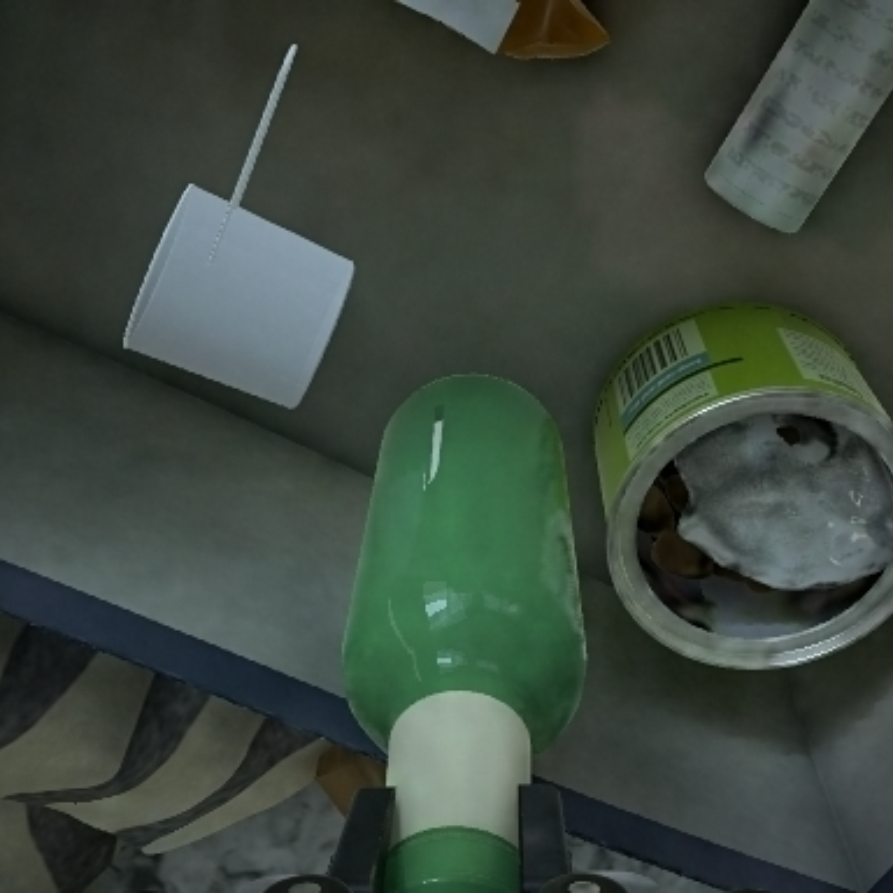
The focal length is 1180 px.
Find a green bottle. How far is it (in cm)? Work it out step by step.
Location: (477, 615)
Opposite edges: (344, 633), (583, 633)
Size in pixels = 583 − 344 = 239 px
Real size ≈ 4.5 cm
Depth = focal length × real size ÷ size in pixels = 1180 × 4.5 ÷ 239 = 22.2 cm
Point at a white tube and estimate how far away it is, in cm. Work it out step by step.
Location: (838, 98)
Opposite edges: (774, 58), (869, 122)
Size in pixels = √((869 − 774)² + (122 − 58)²) = 115 px
Real size ≈ 2.8 cm
Depth = focal length × real size ÷ size in pixels = 1180 × 2.8 ÷ 115 = 28.7 cm
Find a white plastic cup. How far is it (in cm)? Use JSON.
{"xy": [287, 287], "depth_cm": 29.6}
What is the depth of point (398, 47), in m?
0.305
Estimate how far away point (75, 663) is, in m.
0.321
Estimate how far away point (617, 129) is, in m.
0.315
